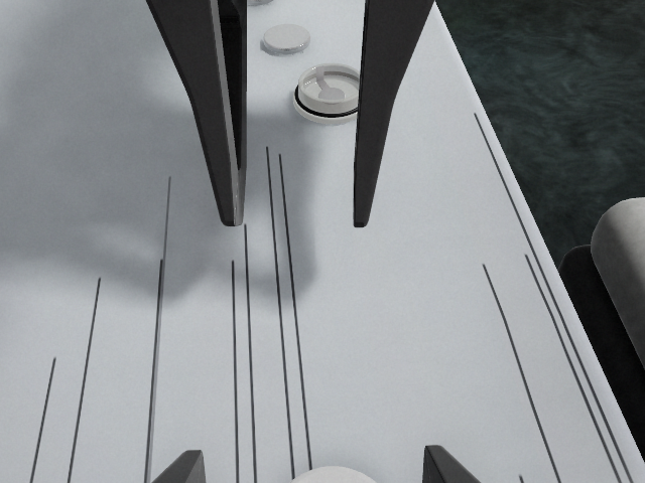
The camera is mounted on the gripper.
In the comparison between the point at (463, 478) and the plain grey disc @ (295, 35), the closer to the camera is the point at (463, 478).
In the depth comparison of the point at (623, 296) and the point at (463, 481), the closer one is the point at (463, 481).
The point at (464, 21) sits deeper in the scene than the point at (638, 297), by 59.5 cm.
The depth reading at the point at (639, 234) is 56.1 cm.
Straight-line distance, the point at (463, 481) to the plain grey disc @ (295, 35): 21.3 cm.
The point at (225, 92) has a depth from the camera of 15.2 cm.
